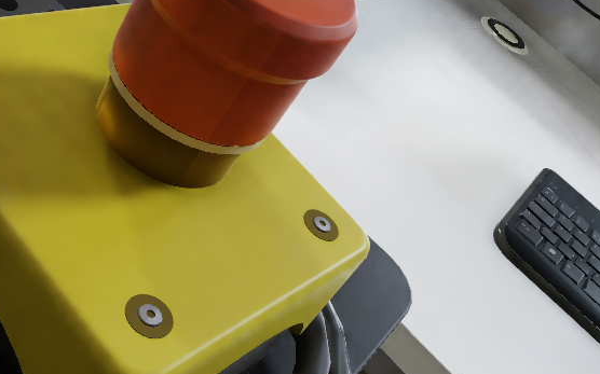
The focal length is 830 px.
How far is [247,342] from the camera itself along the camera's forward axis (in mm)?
148

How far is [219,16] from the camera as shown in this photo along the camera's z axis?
0.128m

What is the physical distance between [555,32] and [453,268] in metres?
0.701

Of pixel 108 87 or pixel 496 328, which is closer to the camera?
pixel 108 87

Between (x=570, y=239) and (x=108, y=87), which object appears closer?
(x=108, y=87)

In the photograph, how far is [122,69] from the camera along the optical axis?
0.144 m

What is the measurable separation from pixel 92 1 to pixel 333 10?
0.643 ft

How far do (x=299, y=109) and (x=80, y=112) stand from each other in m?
0.559

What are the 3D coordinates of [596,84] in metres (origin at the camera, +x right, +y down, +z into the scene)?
(0.418, -0.146, 1.207)

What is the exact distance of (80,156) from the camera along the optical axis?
147 millimetres

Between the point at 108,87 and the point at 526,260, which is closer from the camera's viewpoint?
the point at 108,87

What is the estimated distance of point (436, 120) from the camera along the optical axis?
842mm

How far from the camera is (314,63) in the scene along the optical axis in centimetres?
13.8

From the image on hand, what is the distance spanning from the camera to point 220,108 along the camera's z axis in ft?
0.461

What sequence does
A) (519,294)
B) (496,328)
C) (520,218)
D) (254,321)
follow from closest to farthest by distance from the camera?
(254,321), (496,328), (519,294), (520,218)

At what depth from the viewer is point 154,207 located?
0.487 ft

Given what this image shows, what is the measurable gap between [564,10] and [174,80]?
3.918ft

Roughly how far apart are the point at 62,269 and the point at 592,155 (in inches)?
37.70

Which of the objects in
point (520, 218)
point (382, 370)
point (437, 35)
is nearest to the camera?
point (520, 218)

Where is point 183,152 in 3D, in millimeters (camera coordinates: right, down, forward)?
(-21, -6, 150)

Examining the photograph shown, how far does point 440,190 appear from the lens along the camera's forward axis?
74.6 centimetres

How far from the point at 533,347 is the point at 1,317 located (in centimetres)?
57.6

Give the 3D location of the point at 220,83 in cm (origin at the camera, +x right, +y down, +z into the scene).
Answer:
(-1.3, -1.7, 13.7)
